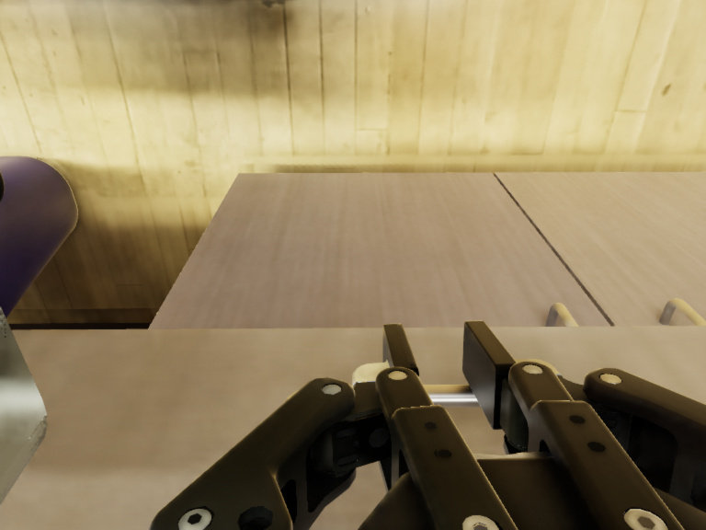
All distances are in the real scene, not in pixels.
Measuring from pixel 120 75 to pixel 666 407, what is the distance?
0.909 metres

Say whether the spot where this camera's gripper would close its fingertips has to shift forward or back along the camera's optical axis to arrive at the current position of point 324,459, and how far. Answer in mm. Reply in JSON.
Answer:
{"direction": "back", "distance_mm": 54}

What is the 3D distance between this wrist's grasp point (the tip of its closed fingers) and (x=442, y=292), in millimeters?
321

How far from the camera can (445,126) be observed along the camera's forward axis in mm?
852

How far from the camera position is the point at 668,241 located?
1.921 ft

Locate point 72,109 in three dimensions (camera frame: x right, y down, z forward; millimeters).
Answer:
(-496, -275, 829)

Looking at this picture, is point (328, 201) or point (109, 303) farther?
point (109, 303)

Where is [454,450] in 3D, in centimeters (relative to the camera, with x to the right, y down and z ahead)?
(1.9, 3.5, 8.9)

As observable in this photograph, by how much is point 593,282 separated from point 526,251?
0.280ft

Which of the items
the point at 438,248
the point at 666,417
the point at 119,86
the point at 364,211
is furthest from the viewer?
the point at 119,86

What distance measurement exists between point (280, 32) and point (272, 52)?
34mm

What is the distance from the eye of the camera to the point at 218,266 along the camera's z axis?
53.2 cm

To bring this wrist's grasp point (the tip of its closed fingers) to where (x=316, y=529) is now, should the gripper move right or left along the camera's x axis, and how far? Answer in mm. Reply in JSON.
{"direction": "left", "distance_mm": 41}

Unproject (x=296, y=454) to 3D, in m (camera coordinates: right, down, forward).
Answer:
(-0.012, 0.040, 0.100)

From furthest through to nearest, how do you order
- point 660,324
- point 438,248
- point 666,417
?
point 438,248 → point 660,324 → point 666,417

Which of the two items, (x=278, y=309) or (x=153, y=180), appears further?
(x=153, y=180)

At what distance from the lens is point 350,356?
0.230 m

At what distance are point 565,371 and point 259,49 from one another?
741 mm

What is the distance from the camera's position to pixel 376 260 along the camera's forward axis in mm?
544

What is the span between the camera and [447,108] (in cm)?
83.5

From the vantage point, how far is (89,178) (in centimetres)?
89.4

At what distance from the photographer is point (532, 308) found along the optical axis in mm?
463

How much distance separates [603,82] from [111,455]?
0.914m

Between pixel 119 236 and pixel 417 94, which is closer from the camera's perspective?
pixel 417 94

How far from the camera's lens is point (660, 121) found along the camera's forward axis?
85.2 cm

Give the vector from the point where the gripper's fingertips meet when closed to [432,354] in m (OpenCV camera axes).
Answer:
(0.010, 0.013, 0.058)

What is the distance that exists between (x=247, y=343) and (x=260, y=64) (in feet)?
2.237
